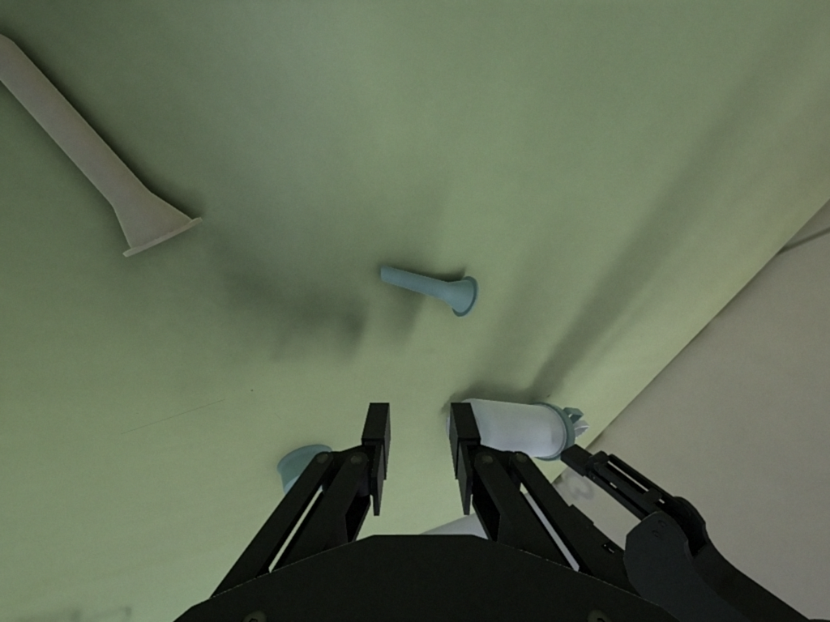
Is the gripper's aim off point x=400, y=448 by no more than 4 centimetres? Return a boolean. false
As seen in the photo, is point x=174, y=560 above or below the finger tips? In the photo, point x=174, y=560 is below the finger tips.
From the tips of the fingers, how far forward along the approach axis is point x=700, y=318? 22.8 centimetres ahead.
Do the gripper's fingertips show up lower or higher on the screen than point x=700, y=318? The gripper's fingertips are lower in the image.
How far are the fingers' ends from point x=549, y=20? approx 15.6 centimetres
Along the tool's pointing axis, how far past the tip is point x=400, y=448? Looks like 9.2 centimetres.
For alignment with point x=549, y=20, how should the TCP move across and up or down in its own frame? Shift 4.6 centimetres to the right and 14.5 centimetres up.
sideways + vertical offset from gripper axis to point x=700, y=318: The sideways and vertical offset from the gripper's axis to point x=700, y=318 is 33.9 centimetres to the right and 3.7 centimetres down.
